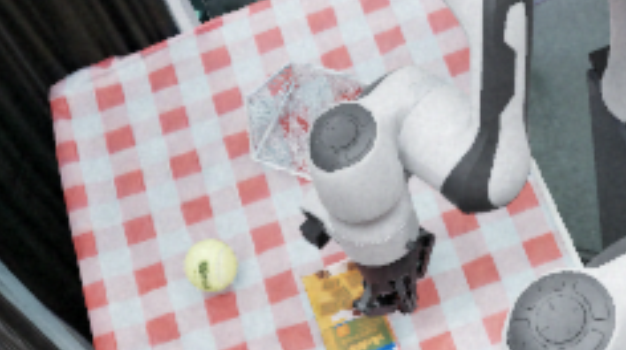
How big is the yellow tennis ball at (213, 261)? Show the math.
Real size ≈ 6.5 cm
Endpoints: (192, 283), (229, 246)
Apparent size = √((229 - 192)² + (283 - 246)²) = 52 px
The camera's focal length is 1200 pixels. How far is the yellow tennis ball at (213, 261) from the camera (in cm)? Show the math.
Distance = focal length · real size / apparent size = 1200 · 6.5 / 52 = 150.0 cm
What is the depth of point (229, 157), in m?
1.650
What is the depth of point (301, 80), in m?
1.689
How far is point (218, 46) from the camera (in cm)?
174.6
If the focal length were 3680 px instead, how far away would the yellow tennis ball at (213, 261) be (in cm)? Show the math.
Distance = focal length · real size / apparent size = 3680 · 6.5 / 52 = 460.0 cm
